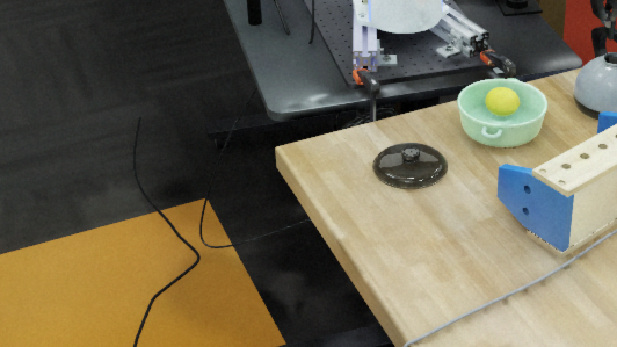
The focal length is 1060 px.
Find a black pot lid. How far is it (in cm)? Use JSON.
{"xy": [389, 168], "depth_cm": 172.6}
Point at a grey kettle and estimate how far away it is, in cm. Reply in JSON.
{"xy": [605, 93], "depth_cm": 185.7}
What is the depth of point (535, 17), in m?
2.221
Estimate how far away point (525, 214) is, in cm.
159.6
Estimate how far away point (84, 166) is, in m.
3.057
